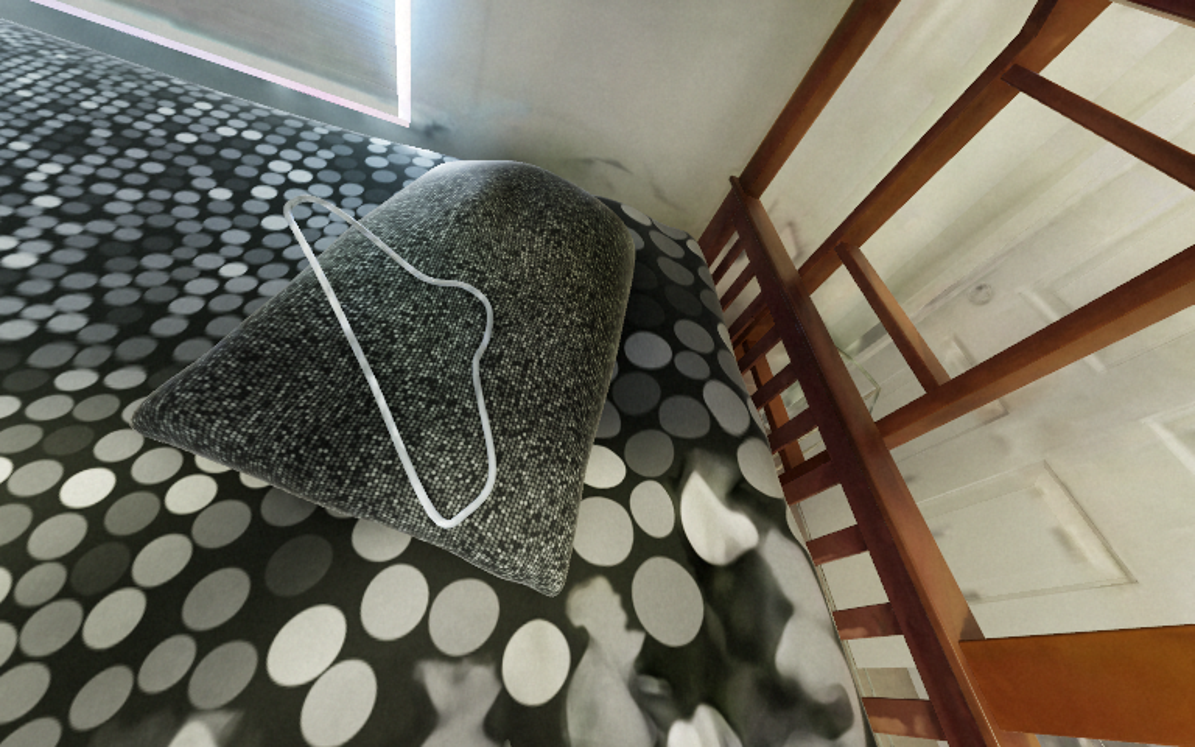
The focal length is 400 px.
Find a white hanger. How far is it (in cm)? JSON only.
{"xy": [410, 469], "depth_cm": 35.4}
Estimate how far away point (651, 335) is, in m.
0.718
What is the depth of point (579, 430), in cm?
46.5
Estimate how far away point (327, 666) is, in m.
0.359
